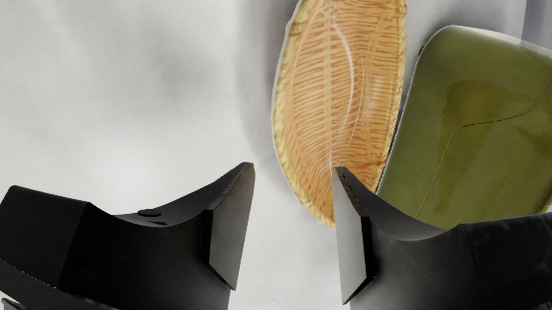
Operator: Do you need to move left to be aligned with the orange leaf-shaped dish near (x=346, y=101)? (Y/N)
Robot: N
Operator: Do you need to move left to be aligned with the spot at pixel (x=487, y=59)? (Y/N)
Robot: N
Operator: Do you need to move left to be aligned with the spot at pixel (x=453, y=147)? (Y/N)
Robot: N
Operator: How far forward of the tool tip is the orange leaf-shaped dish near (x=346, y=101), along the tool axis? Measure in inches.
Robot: 3.4 inches
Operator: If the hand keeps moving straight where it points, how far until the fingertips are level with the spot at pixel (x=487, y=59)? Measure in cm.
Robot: 9.6 centimetres
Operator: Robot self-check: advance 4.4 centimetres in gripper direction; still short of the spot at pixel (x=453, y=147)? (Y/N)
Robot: Y
